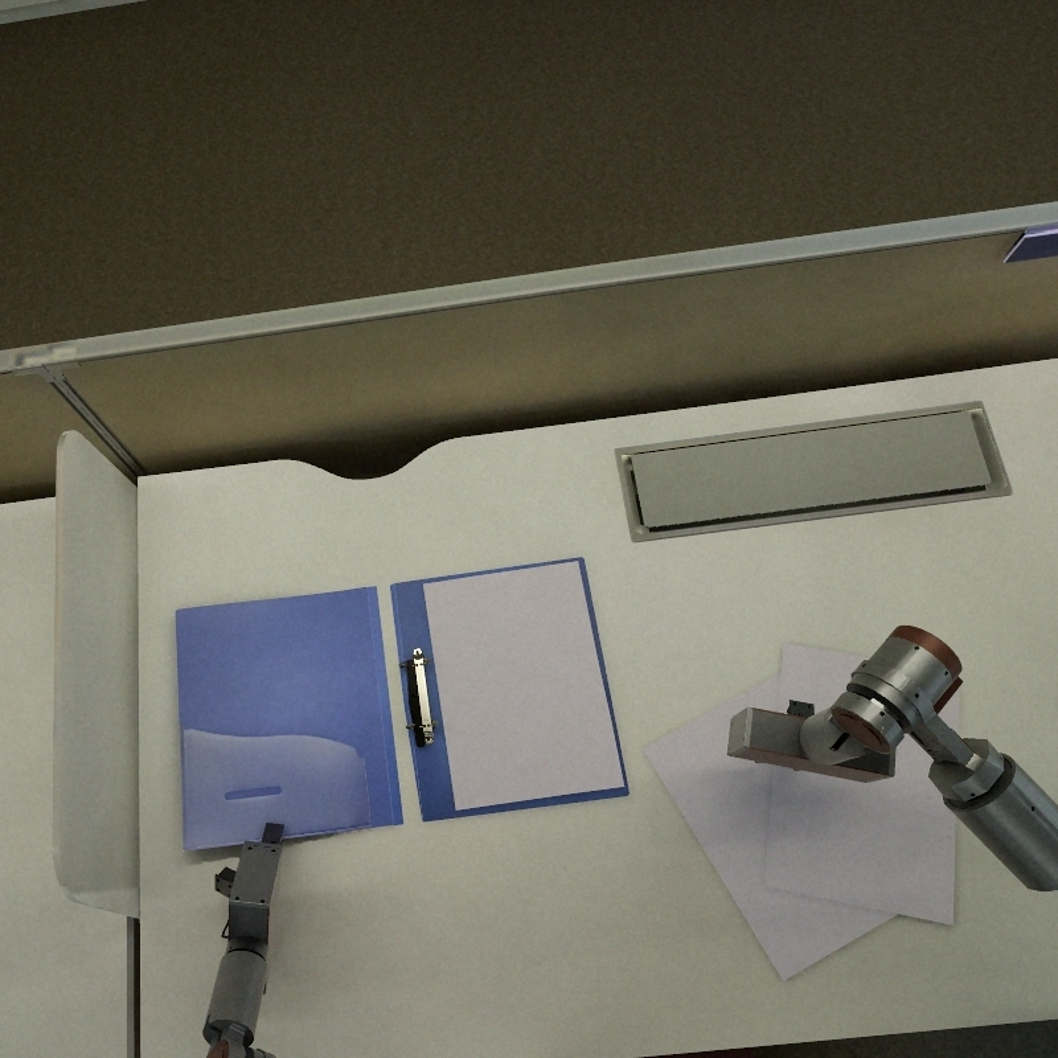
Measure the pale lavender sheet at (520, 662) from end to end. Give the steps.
True span ≈ 29.6 cm
Edge pixels: (507, 571), (540, 798)
Apparent span = √((540 − 507)² + (798 − 571)²) = 229 px
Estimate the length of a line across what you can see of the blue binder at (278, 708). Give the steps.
True span ≈ 31.3 cm
Edge pixels: (266, 599), (293, 838)
Apparent span = √((293 − 266)² + (838 − 599)²) = 241 px
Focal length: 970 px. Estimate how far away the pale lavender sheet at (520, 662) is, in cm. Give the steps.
Distance from the camera = focal length × true span ÷ apparent span = 970 × 29.6 ÷ 229 = 125.4 cm
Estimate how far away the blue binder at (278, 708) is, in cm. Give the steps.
Distance from the camera = focal length × true span ÷ apparent span = 970 × 31.3 ÷ 241 = 126.0 cm
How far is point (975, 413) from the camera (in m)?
1.319
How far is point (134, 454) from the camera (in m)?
1.399
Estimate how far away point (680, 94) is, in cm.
245.5
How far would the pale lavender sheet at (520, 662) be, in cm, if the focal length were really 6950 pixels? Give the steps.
Distance from the camera = focal length × true span ÷ apparent span = 6950 × 29.6 ÷ 229 = 898.3 cm
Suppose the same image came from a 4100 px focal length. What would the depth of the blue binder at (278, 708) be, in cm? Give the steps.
Distance from the camera = focal length × true span ÷ apparent span = 4100 × 31.3 ÷ 241 = 532.5 cm
